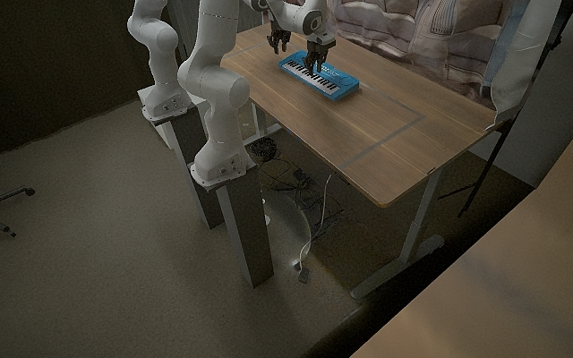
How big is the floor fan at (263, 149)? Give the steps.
Physical size ≈ 20.2 cm
Edge pixels: (250, 149), (276, 149)
Size in the image = 276 - 250 = 26 px
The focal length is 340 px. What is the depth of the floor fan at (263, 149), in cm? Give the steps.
Distance = focal length × physical size / size in the image = 340 × 20.2 / 26 = 264.2 cm
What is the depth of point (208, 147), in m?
1.209
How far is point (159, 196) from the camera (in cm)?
238.3
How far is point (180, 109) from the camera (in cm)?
154.3
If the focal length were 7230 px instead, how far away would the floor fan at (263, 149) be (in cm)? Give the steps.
Distance = focal length × physical size / size in the image = 7230 × 20.2 / 26 = 5617.2 cm
